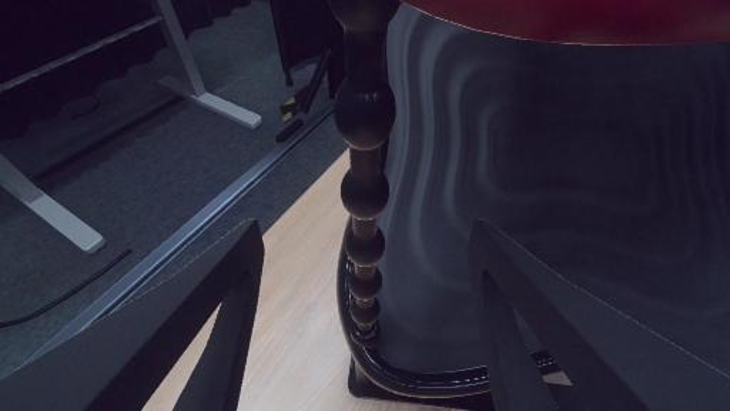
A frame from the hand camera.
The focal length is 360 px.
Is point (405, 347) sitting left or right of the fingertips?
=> Hmm, right.
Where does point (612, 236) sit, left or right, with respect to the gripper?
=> Right, as far as I can tell.
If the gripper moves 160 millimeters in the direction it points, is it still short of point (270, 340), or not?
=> no
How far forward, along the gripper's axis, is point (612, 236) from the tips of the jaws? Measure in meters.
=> About 0.077 meters along the axis.
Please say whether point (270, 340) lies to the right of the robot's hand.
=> no
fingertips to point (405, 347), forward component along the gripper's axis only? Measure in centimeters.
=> Close to 2.8 centimeters.
